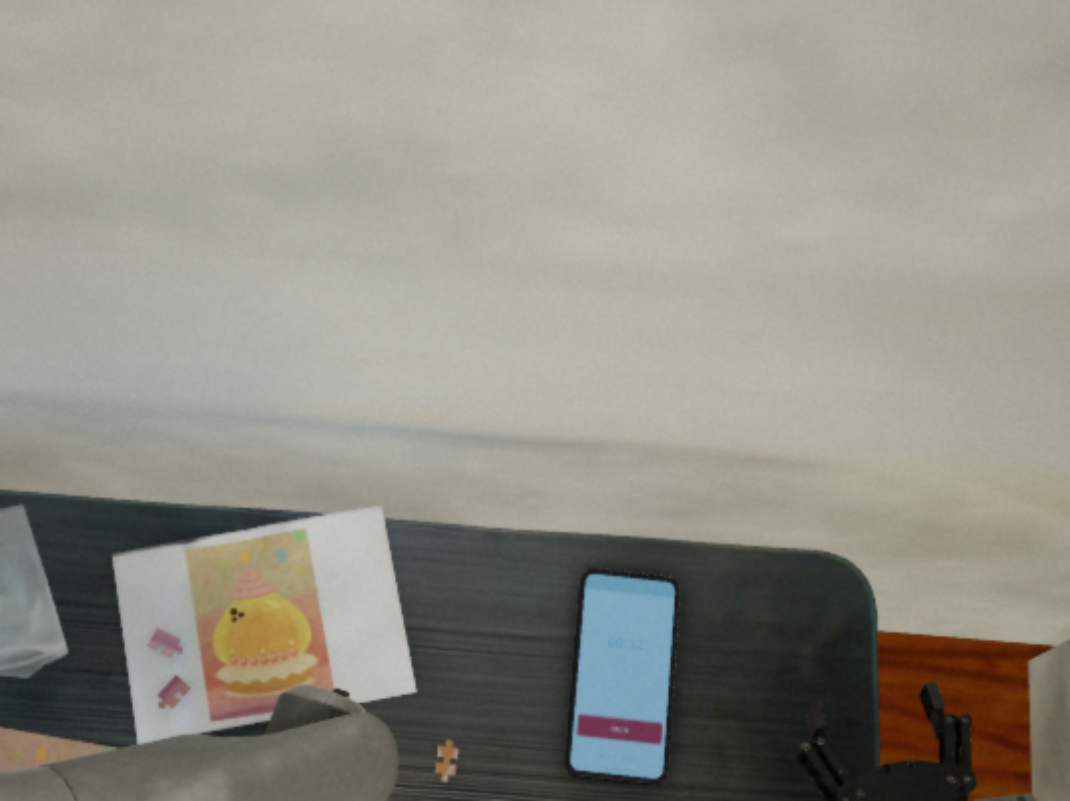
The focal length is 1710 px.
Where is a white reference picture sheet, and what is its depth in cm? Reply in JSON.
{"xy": [261, 641], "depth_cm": 132.3}
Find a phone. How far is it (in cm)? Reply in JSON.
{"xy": [601, 725], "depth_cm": 131.0}
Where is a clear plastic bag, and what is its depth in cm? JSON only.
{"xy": [5, 605], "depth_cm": 131.6}
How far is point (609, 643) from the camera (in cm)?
133.0
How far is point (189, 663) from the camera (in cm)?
131.4
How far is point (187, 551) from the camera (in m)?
1.340
